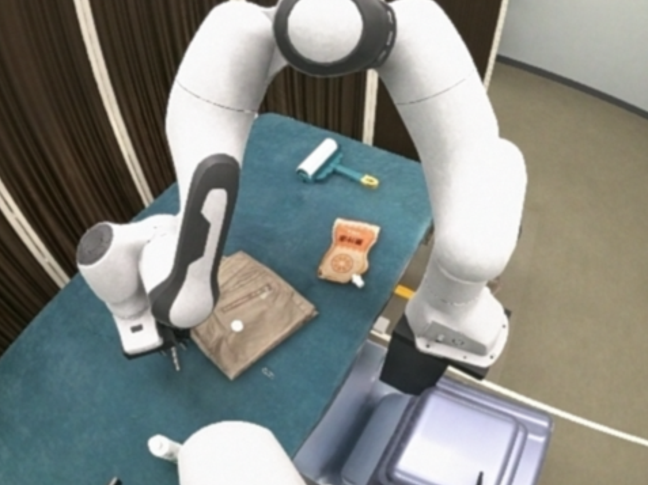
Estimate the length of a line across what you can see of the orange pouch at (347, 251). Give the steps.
Actual size ≈ 8.5 cm
Opposite edges: (331, 246), (366, 257)
Size in the image = √((366 - 331)² + (257 - 246)²) = 37 px
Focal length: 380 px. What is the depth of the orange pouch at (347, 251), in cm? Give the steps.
Depth = focal length × actual size / size in the image = 380 × 8.5 / 37 = 87.3 cm
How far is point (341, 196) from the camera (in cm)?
103.3
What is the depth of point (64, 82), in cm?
97.2
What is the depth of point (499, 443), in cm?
56.1
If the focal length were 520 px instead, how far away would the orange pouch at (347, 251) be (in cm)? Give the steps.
Depth = focal length × actual size / size in the image = 520 × 8.5 / 37 = 119.5 cm
